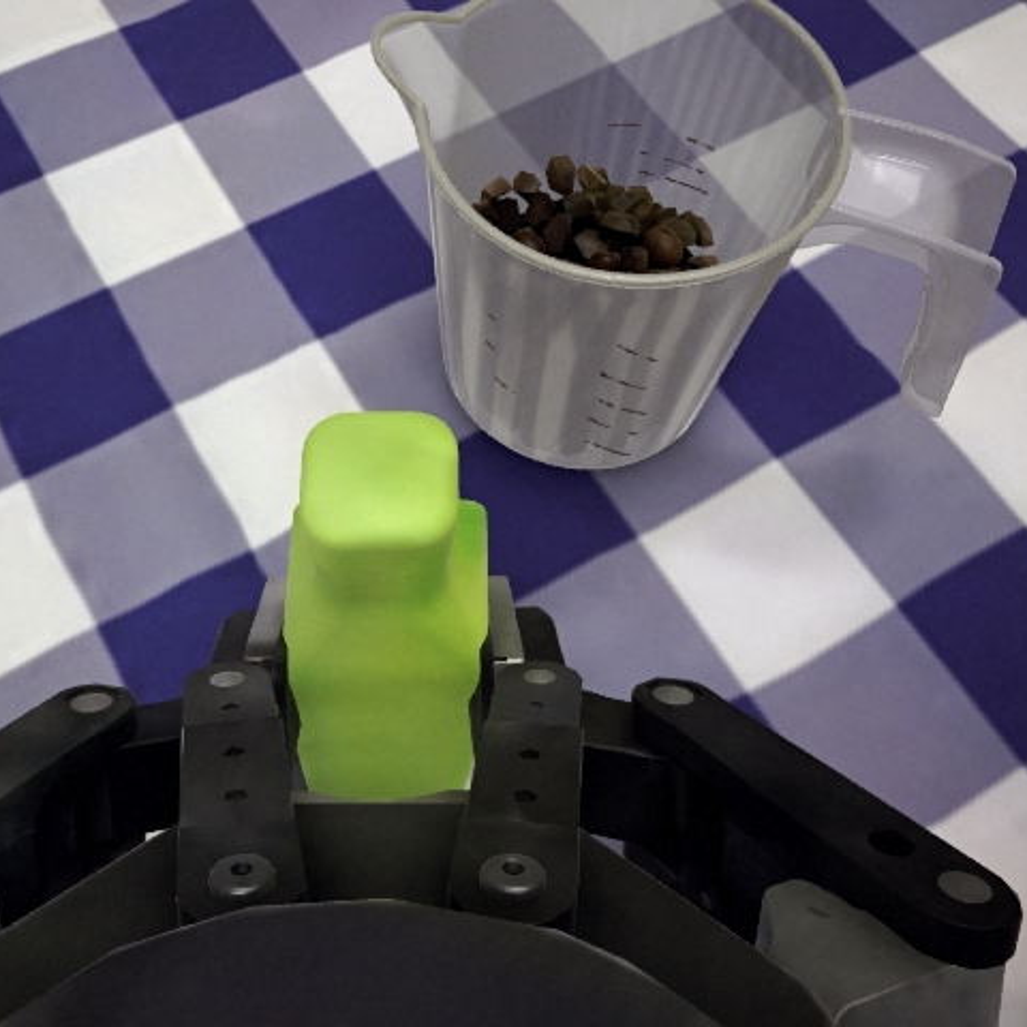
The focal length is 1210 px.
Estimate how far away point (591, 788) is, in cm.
16.6
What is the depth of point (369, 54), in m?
0.357
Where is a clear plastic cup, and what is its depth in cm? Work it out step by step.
Pixel: (561, 354)
Endpoints: (434, 251), (1009, 160)
Size in pixels = sqrt((1009 - 434)**2 + (251 - 160)**2) = 582 px
Physical size ~ 11.0 cm
Distance from the camera = focal length * physical size / size in pixels = 1210 * 11.0 / 582 = 22.9 cm
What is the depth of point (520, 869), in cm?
11.6
